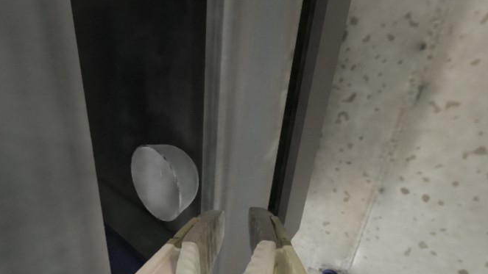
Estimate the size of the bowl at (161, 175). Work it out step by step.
True size ≈ 12.5 cm
Edges: (164, 144), (164, 221)
Size in the image = 221 − 144 = 77 px
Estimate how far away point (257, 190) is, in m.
0.319
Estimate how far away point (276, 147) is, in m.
0.327
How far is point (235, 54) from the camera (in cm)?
19.7
